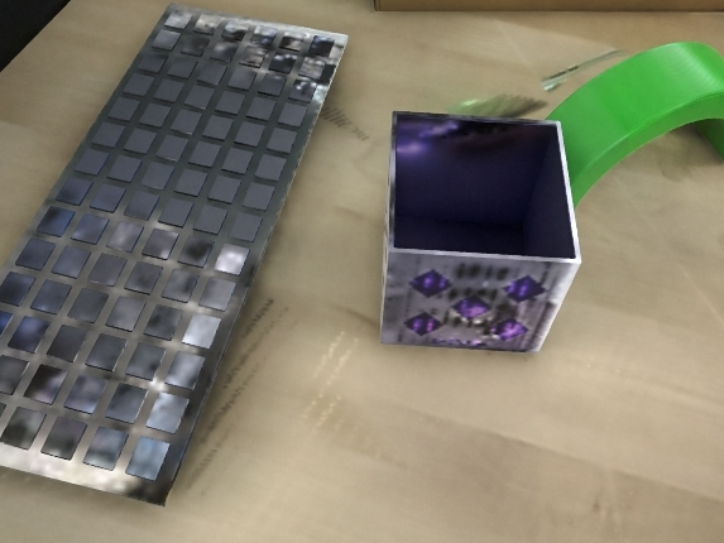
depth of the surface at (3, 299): 33.0 centimeters
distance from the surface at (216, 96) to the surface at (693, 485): 31.8 centimeters
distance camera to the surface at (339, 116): 43.5 centimeters
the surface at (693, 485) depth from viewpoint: 31.7 centimeters
